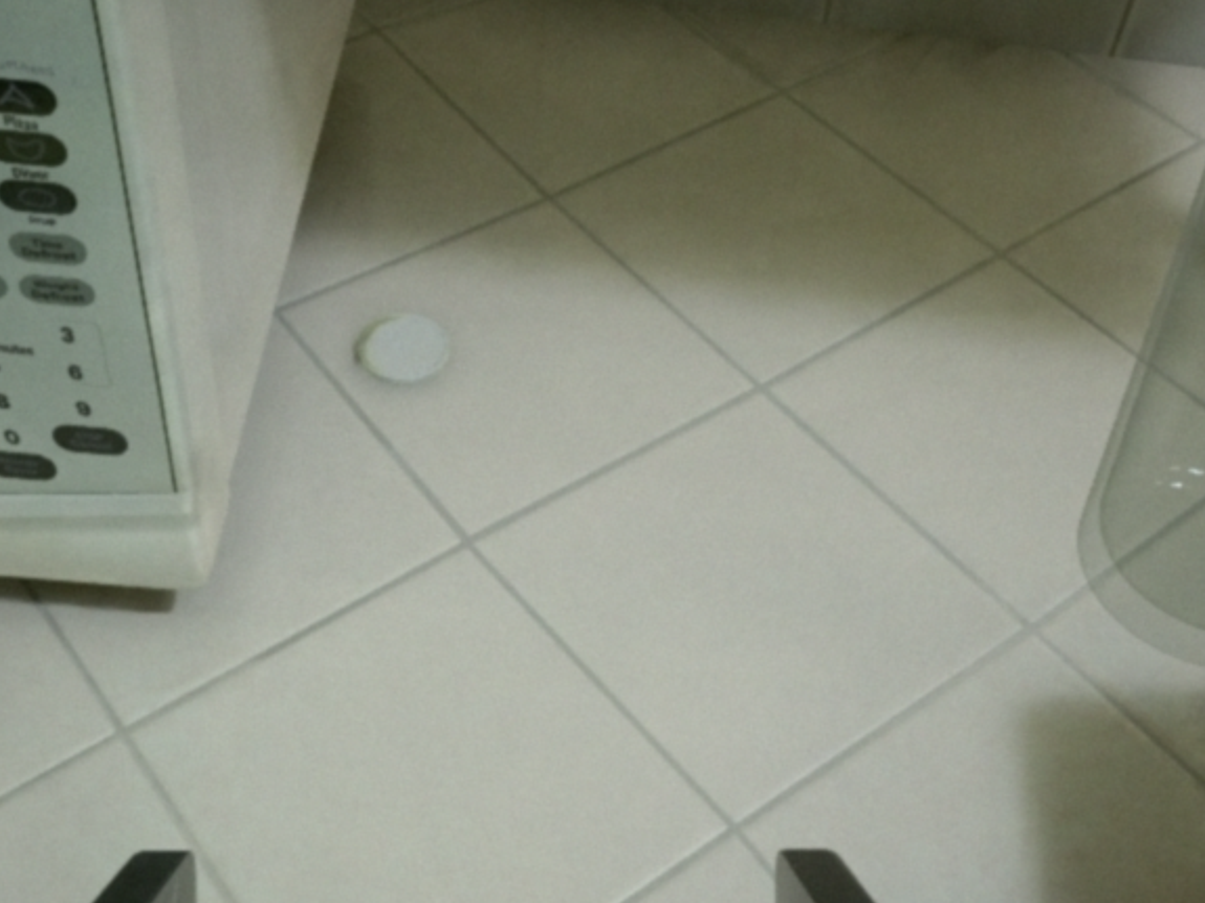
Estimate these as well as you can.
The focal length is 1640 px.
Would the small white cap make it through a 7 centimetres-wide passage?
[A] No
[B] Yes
B
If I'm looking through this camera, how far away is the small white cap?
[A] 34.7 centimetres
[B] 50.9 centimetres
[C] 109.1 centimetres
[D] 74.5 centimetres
B
